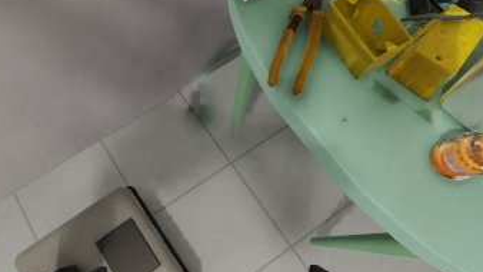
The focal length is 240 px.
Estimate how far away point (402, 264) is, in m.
1.013
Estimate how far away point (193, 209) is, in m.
1.077
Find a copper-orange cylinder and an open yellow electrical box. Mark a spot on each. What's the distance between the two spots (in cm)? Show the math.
Copper-orange cylinder: pixel (475, 156), depth ~ 28.0 cm
Open yellow electrical box: pixel (352, 15), depth ~ 37.5 cm
Difference in the image plane ~ 24.2 cm
Depth difference = 37.5 - 28.0 = 9.5 cm
Total distance = sqrt(difference in the image plane**2 + depth difference**2) = sqrt(24.2**2 + 9.5**2) = 26.0 cm
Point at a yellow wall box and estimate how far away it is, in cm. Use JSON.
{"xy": [452, 52], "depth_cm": 31.1}
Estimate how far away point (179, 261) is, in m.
0.924
